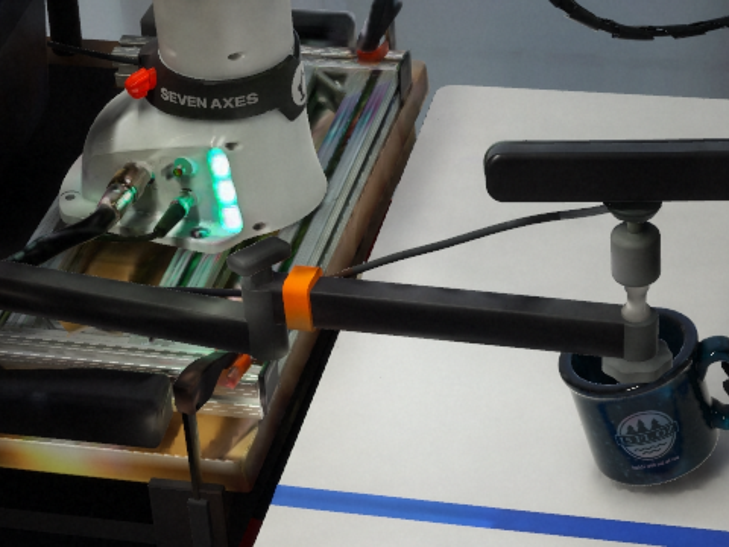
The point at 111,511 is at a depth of 2.23 metres.
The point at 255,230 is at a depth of 2.00 metres.
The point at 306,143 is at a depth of 2.01 metres.
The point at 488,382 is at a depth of 1.92 metres.
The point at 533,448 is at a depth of 1.85 metres.
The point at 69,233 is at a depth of 1.95 metres.
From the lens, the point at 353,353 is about 1.97 metres away.
